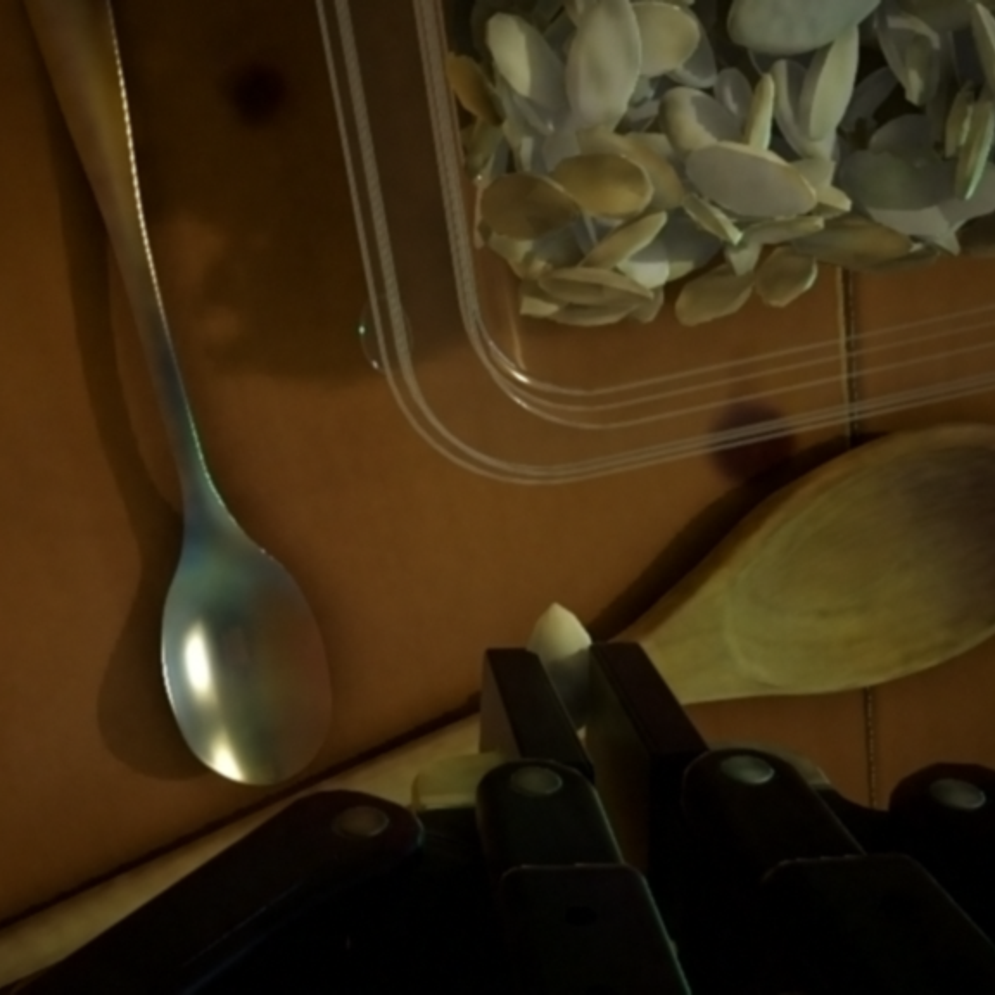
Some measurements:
<question>if the hand moves 6 cm straight ahead, does it still fall short of the metal spoon @ [235, 603]
[A] Yes
[B] No</question>
<answer>[A] Yes</answer>
<question>Looking at the gripper, is the metal spoon @ [235, 603] off to its left or its right?
[A] left
[B] right</question>
<answer>[A] left</answer>
